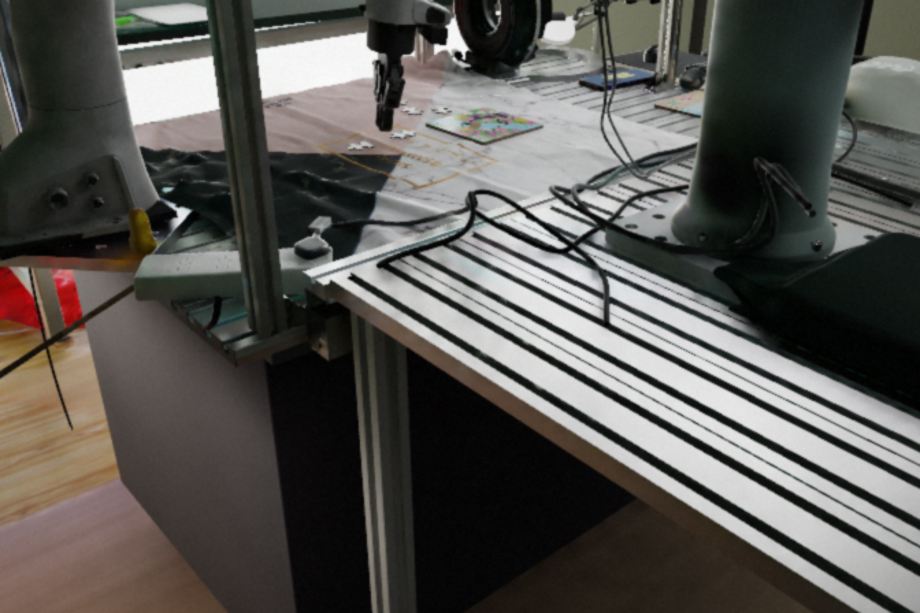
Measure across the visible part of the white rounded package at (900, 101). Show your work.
Actual span: about 10.3 cm
Endpoints: (894, 128), (910, 58)
Span in pixels = sqrt((910 - 894)^2 + (128 - 58)^2) = 72 px
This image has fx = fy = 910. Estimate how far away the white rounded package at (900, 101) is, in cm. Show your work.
Distance = focal length * actual span / span in pixels = 910 * 10.3 / 72 = 130.2 cm
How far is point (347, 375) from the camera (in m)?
1.097
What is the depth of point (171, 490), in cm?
146.9
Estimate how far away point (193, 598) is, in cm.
160.1
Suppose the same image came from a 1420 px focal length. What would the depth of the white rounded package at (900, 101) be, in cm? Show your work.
Distance = focal length * actual span / span in pixels = 1420 * 10.3 / 72 = 203.1 cm
